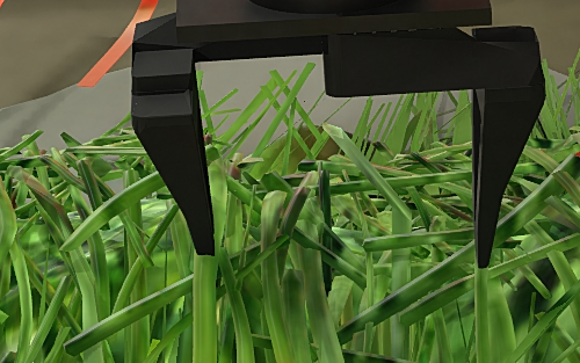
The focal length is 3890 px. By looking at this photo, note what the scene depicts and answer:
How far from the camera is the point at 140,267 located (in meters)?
1.32

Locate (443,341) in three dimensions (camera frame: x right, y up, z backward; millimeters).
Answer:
(52, -54, -1322)

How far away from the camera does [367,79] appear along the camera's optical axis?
49.82 inches

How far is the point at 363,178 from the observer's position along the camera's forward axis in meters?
1.54

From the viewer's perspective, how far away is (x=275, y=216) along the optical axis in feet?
4.44

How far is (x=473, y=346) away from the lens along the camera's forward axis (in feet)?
4.47

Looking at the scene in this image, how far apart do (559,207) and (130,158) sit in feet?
0.89

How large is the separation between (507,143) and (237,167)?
221mm

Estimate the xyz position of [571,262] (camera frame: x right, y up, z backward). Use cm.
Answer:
(10.0, -2.9, -137.6)

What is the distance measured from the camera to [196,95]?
1311 millimetres

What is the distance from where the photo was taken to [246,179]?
4.972 feet

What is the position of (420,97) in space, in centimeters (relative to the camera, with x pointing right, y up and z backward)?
(6.1, 3.9, -182.1)

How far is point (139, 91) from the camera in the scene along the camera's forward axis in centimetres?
128.4

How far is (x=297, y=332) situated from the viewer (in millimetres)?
1285
